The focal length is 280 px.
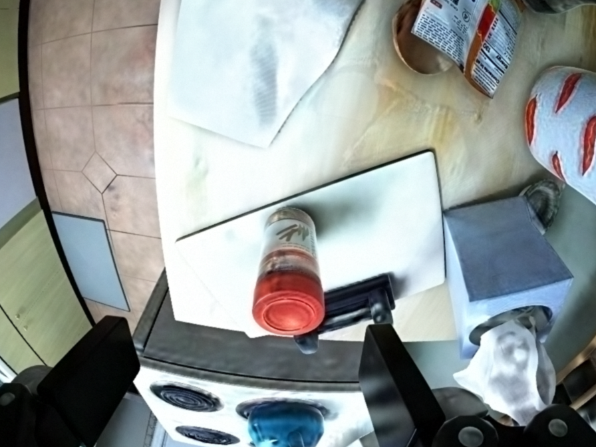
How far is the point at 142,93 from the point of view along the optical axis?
1.010 metres

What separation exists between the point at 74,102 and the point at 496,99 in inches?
62.31

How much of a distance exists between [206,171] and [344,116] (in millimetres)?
145

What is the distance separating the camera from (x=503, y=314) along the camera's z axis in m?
0.220

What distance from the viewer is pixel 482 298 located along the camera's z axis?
192 mm

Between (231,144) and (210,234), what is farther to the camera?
(210,234)

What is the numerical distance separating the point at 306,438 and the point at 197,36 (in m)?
0.700

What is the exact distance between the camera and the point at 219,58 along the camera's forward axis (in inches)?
7.94

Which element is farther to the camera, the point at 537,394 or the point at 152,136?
the point at 152,136

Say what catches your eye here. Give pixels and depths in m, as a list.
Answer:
- food packet (447,12): 0.151 m
- red capped spice jar (282,253): 0.218 m
- blue kettle (273,434): 0.481 m
- white napkin (218,76): 0.210 m

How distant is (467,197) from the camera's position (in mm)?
288

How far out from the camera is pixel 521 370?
162 millimetres

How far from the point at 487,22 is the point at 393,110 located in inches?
5.07

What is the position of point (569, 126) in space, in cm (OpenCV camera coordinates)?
(25.7, -9.1, 16.5)

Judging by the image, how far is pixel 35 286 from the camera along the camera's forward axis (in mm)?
1142

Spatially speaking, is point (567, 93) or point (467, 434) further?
point (567, 93)

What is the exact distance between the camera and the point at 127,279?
5.245 ft

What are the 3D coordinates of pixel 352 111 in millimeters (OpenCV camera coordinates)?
(50, -102, 239)
